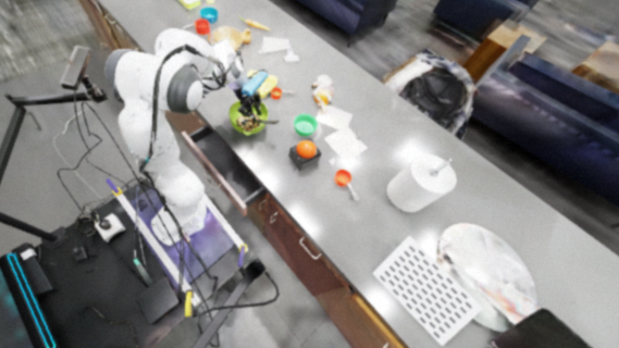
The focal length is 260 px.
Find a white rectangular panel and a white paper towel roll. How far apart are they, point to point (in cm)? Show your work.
White rectangular panel: pixel (454, 309), depth ≈ 91.1 cm
White paper towel roll: pixel (408, 182), depth ≈ 100.0 cm
Gap across the image ≈ 45.2 cm
Depth gap = 100.0 - 91.1 = 8.9 cm
Distance = sqrt(gap across the image^2 + depth gap^2) = sqrt(45.2^2 + 8.9^2) = 46.1 cm
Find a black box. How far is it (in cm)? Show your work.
Location: (302, 153)
Opposite edges: (293, 161), (317, 146)
Size in pixels = sqrt((317 - 293)^2 + (161 - 146)^2) = 28 px
Physical size ≈ 12.7 cm
Distance = focal length * physical size / size in pixels = 260 * 12.7 / 28 = 117.9 cm
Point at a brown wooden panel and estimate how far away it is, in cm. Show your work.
Location: (312, 281)
Opposite edges: (265, 218), (329, 291)
Size in pixels = sqrt((329 - 265)^2 + (291 - 218)^2) = 97 px
Physical size ≈ 51.0 cm
Distance = focal length * physical size / size in pixels = 260 * 51.0 / 97 = 136.7 cm
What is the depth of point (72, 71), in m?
0.821
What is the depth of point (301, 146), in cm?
112.4
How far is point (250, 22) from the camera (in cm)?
168.1
